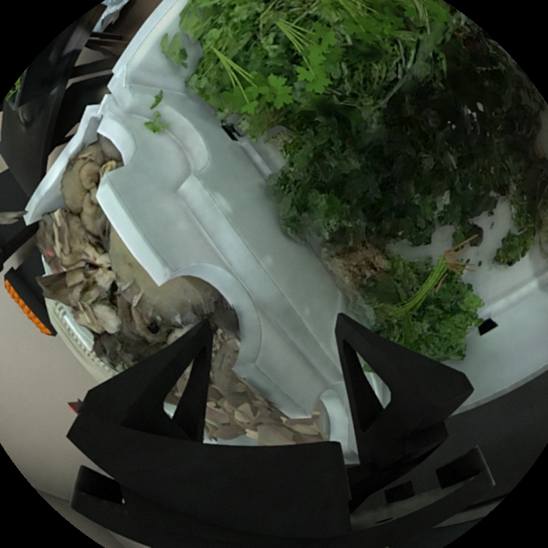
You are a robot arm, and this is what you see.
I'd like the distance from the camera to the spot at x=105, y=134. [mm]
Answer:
I'd say 147 mm.
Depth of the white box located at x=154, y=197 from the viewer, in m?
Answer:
Approximately 0.149 m.
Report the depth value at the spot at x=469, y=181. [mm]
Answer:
I'd estimate 183 mm.
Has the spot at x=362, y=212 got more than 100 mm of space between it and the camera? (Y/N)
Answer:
Y.
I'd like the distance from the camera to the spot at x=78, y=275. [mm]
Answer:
Roughly 216 mm from the viewpoint.
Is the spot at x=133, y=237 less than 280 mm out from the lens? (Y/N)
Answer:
Y.
